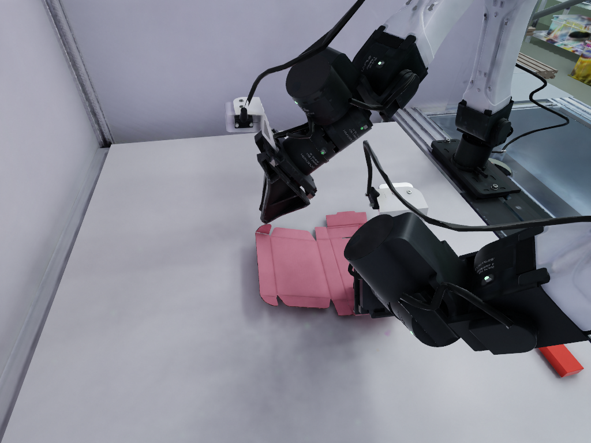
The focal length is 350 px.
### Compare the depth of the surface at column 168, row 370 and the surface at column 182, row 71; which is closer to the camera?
surface at column 168, row 370

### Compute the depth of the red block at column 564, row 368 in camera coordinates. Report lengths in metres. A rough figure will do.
0.42

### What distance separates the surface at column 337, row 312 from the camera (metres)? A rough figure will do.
0.48

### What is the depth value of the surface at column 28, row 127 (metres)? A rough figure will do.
0.55

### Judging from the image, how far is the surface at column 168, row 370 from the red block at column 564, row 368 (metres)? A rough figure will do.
0.47

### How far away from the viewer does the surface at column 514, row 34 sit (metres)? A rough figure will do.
0.51

